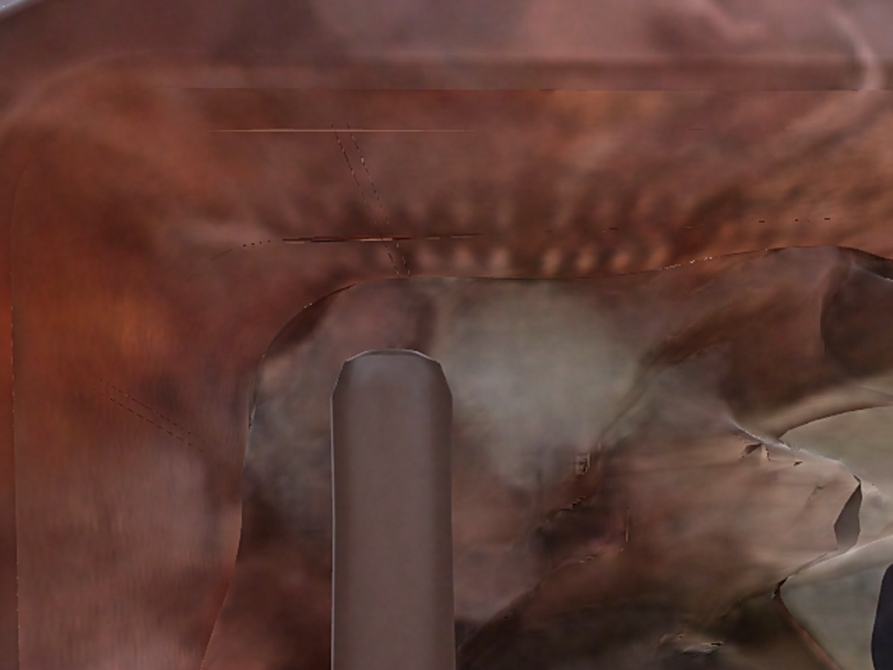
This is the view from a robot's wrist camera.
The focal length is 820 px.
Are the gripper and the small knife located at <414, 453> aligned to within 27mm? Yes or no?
Yes

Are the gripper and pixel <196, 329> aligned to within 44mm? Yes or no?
No

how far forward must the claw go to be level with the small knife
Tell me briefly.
59mm along the approach axis.

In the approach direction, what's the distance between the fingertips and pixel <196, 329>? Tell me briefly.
107mm in the pointing direction.

